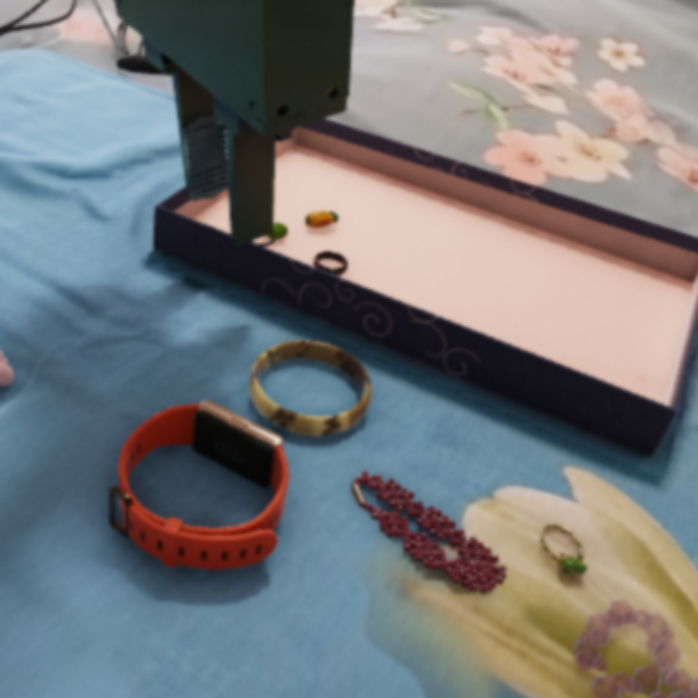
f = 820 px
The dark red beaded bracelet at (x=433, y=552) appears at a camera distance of thirty-five centimetres.
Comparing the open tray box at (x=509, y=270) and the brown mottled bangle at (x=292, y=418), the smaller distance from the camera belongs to the brown mottled bangle.
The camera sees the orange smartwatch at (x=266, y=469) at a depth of thirty-six centimetres.
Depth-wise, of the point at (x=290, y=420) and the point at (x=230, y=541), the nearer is the point at (x=230, y=541).
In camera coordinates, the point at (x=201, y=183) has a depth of forty-five centimetres.
